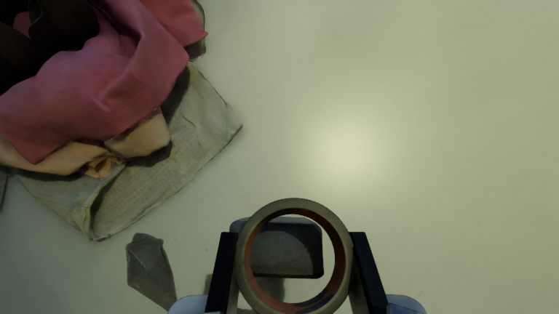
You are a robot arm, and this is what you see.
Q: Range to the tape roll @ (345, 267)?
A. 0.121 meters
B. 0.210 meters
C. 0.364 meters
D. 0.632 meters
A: A. 0.121 meters
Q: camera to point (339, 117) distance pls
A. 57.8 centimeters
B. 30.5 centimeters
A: B. 30.5 centimeters
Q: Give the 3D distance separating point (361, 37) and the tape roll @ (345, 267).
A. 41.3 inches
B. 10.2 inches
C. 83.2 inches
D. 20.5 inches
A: B. 10.2 inches
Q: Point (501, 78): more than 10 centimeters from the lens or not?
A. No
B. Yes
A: B. Yes
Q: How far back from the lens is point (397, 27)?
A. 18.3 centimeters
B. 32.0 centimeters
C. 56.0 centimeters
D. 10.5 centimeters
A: B. 32.0 centimeters
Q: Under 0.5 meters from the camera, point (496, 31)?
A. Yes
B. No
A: A. Yes
